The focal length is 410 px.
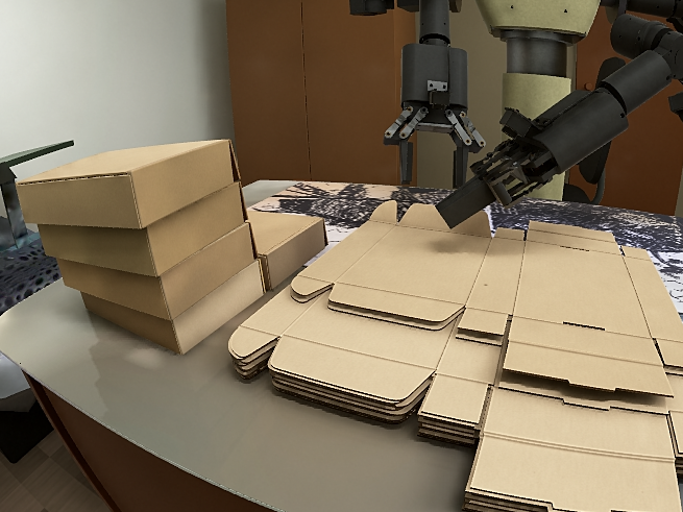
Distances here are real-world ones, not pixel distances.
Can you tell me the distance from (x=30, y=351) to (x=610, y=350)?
529 millimetres

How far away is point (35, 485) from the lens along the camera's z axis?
88.1 centimetres

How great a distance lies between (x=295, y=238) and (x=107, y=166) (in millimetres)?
228

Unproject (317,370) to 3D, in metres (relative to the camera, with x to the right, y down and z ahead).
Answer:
(-0.017, 0.078, 0.274)

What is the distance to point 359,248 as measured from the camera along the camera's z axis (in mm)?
456

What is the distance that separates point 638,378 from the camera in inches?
8.35

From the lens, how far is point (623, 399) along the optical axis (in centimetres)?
20.9

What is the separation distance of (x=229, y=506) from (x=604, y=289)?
15.99 inches

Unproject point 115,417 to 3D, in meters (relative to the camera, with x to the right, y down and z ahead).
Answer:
(-0.173, 0.120, 0.264)

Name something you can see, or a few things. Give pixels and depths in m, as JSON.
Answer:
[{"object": "brown flat cardboard blank", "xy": [401, 259], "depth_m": 0.425}, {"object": "flat box blank", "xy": [525, 454], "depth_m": 0.190}, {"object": "brown box", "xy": [205, 269], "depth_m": 0.343}]

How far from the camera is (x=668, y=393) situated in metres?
0.19

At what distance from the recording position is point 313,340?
0.31 meters

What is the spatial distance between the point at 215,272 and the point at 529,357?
0.27 m

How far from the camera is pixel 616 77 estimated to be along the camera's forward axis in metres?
0.34

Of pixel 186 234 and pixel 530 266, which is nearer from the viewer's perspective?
pixel 186 234

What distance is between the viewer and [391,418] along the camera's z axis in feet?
0.81

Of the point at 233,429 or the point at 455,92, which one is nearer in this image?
the point at 233,429

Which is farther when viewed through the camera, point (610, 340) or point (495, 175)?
point (495, 175)
